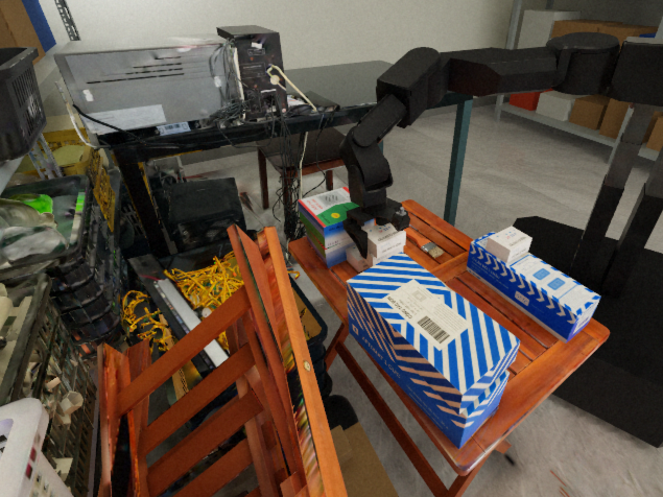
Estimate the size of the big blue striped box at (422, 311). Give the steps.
Physical size: about 25.2 cm
Edges: (375, 264), (493, 382)
Size in pixels = sqrt((493 - 375)^2 + (382 - 264)^2) = 167 px
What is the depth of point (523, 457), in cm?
93.4
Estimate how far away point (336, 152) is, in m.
1.586
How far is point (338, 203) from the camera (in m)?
0.843
